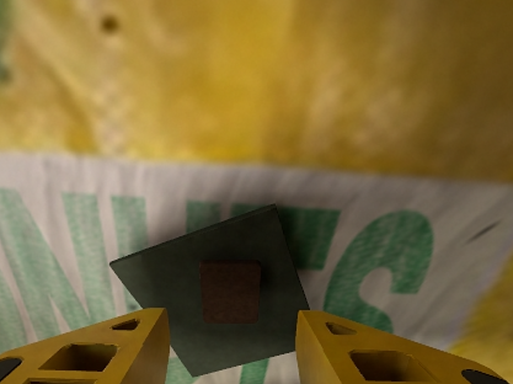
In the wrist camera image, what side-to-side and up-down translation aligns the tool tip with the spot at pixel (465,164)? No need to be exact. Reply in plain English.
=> In the wrist camera view, aligning the jaws with the spot at pixel (465,164) takes a move of 2 inches right and 2 inches up.
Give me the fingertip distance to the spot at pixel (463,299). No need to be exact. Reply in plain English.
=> From the end effector fingertips to the spot at pixel (463,299) it is 3 inches.
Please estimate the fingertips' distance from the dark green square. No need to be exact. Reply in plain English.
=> The straight-line distance between the gripper tips and the dark green square is 1 inch.
